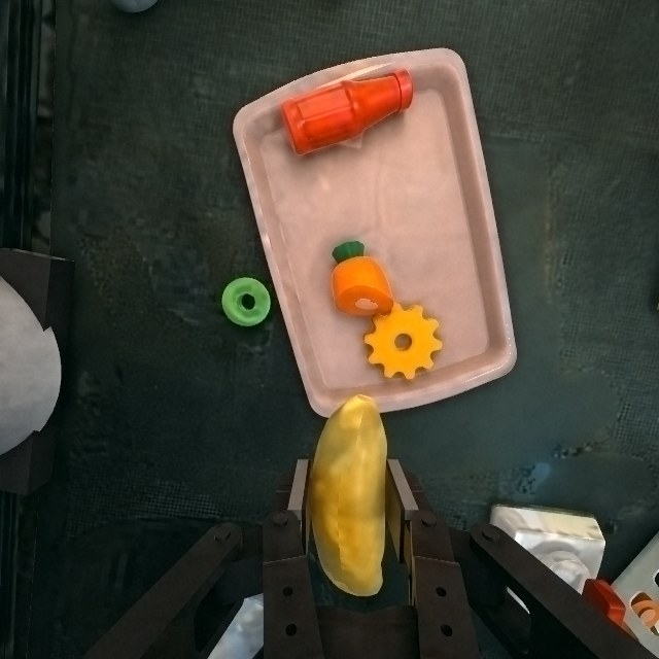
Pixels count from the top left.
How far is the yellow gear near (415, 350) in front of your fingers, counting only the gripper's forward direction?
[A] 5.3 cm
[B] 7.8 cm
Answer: [B]
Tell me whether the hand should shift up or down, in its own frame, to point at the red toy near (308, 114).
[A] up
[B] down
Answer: [A]
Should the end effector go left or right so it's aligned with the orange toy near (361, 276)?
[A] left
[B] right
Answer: [B]
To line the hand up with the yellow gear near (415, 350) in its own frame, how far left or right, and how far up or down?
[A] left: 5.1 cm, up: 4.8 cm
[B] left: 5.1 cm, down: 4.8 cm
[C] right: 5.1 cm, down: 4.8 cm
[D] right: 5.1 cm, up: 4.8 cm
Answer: [D]
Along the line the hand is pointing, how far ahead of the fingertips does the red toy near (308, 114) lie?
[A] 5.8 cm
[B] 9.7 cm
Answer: [A]
